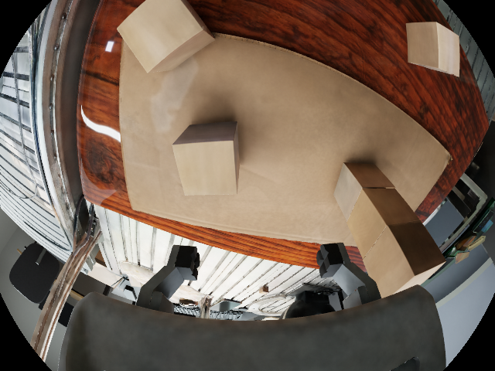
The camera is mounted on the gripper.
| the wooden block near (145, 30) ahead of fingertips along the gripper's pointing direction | 8.8 centimeters |
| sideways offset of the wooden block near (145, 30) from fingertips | left: 9.1 centimeters |
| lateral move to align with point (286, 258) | right: 8.0 centimeters |
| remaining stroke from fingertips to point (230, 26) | 15.5 centimeters |
